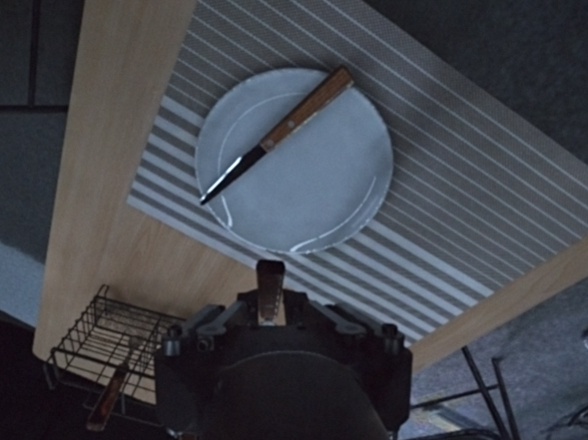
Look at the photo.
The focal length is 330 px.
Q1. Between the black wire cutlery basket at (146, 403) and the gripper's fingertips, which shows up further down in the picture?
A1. The black wire cutlery basket at (146, 403).

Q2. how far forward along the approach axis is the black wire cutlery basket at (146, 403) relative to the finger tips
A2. Approximately 8.0 inches.

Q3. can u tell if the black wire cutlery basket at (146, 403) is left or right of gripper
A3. Left.

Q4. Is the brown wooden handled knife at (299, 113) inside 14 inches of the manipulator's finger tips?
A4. Yes.

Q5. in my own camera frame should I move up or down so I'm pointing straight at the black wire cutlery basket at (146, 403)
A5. Down.

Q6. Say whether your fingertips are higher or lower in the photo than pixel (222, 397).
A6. Higher.

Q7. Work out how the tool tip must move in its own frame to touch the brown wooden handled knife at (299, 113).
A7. Right: 1.2 inches, then up: 5.6 inches, then forward: 3.1 inches.

